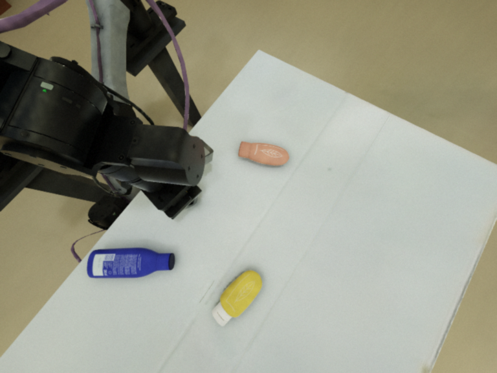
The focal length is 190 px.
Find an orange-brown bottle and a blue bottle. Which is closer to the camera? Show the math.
Orange-brown bottle: pixel (259, 153), depth ≈ 38.5 cm
Blue bottle: pixel (105, 261), depth ≈ 34.6 cm
Depths: 34.6 < 38.5
Answer: blue bottle
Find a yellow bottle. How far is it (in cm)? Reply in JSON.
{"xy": [242, 296], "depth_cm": 31.9}
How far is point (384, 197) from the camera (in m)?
0.371
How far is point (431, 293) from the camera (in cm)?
32.4
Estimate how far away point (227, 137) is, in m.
0.431
